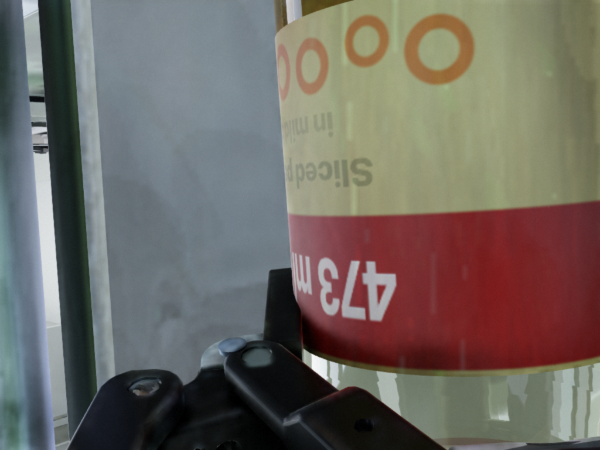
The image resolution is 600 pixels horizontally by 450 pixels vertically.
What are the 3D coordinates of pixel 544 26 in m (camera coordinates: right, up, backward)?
(0.038, 0.031, -0.105)

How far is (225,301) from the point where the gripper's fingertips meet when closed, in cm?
11.9

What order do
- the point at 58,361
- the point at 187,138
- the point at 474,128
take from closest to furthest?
the point at 474,128
the point at 187,138
the point at 58,361

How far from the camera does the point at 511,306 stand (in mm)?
108

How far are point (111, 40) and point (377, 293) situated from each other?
15.9 cm

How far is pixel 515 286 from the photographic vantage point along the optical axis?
0.108m

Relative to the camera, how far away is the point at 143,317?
0.242m

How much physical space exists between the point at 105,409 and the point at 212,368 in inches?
0.97

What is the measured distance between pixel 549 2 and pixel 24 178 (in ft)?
0.622

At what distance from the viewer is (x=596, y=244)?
0.111 meters

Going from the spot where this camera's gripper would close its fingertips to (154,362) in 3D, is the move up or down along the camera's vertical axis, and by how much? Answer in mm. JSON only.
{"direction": "down", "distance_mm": 36}

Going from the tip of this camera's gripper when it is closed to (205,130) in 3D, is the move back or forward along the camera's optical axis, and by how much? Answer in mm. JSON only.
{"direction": "forward", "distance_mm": 94}

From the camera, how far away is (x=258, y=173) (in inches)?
11.08

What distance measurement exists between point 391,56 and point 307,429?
0.195ft

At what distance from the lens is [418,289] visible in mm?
111

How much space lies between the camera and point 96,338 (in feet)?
0.760

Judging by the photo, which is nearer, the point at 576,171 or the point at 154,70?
the point at 576,171

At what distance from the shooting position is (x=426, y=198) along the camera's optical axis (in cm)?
10.9

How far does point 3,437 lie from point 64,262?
0.067m

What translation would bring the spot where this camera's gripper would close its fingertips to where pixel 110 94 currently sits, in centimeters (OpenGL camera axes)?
(-9.9, 5.9, -6.4)

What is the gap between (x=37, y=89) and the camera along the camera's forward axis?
3.029 ft

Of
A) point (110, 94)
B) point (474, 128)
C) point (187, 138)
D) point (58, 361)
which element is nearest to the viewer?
point (474, 128)

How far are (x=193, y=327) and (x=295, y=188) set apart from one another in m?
0.139

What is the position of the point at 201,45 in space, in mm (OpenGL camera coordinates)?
(-38, 69, -259)

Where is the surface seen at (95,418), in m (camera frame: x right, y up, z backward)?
(-0.031, -0.029, -0.101)

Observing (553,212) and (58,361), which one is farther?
(58,361)

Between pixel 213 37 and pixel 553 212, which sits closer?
pixel 553 212
